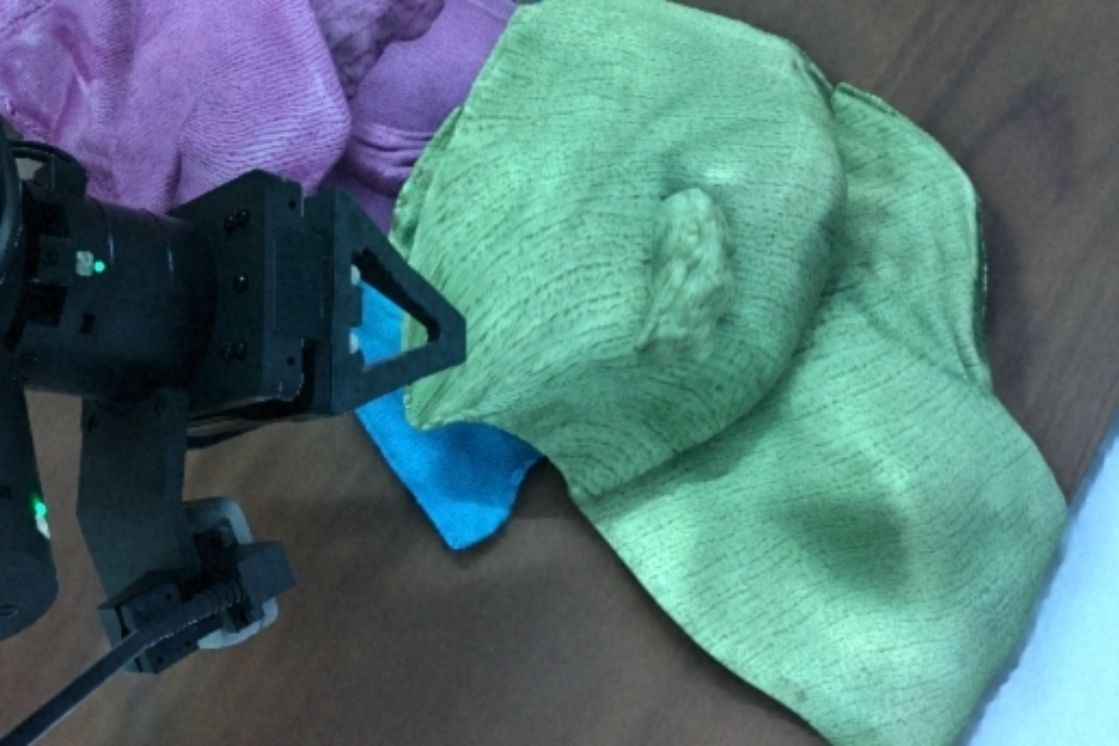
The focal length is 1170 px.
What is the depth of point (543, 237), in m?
0.448
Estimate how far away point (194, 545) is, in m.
0.321
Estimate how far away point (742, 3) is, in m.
0.529
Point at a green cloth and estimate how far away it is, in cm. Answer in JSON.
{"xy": [636, 276], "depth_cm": 43.8}
